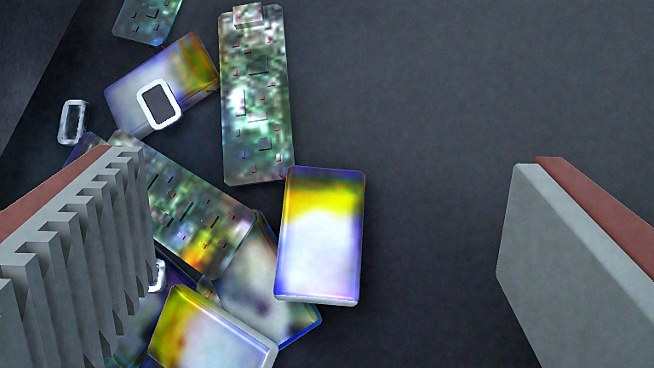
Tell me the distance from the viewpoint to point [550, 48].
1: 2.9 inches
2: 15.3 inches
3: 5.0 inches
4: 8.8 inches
3

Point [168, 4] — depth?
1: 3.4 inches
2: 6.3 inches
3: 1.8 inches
2

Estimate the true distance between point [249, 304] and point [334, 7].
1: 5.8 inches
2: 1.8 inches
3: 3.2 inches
3

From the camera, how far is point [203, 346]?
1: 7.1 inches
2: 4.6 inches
2

